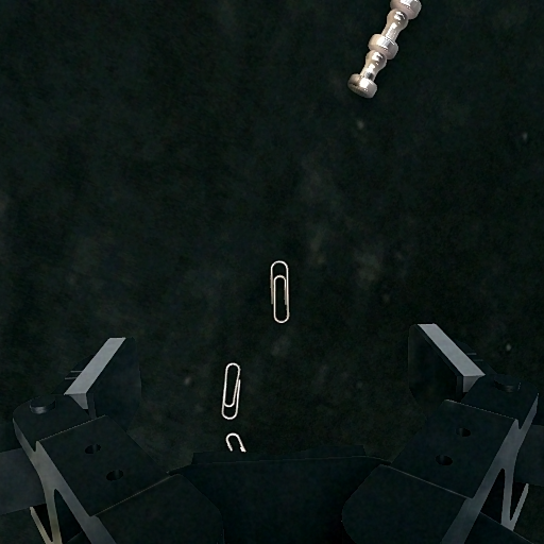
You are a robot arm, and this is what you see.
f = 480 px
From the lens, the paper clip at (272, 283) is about 214 millimetres away.
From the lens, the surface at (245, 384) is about 229 millimetres away.
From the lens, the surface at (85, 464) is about 75 millimetres away.
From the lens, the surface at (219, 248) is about 213 millimetres away.
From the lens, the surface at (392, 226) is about 213 millimetres away.
